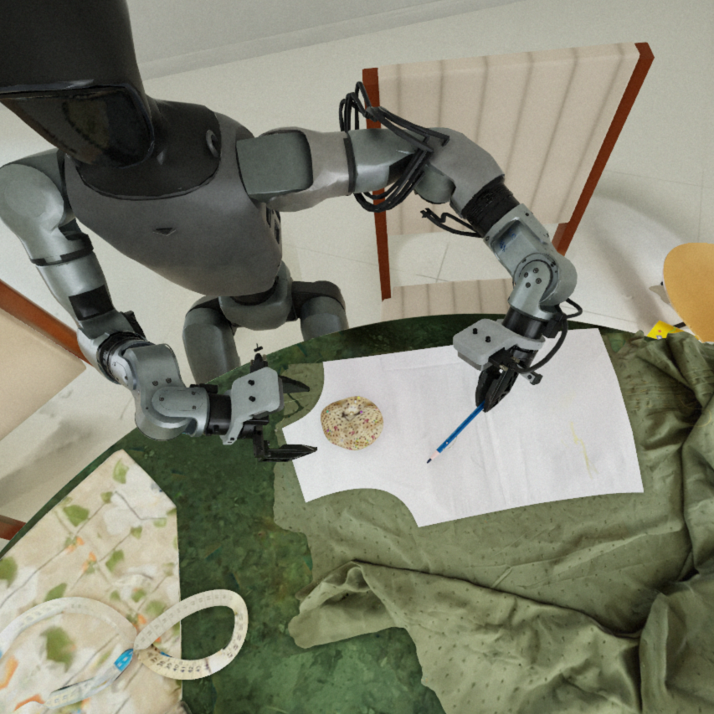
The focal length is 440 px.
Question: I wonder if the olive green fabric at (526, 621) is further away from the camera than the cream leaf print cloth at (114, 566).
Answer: No.

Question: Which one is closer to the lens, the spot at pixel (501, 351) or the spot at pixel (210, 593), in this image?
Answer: The spot at pixel (501, 351).

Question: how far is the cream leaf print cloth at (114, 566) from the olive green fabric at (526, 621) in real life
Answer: 53.4 cm.

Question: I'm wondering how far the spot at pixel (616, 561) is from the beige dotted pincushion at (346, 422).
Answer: 38.5 cm.

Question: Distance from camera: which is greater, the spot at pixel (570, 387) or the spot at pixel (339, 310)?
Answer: The spot at pixel (339, 310).

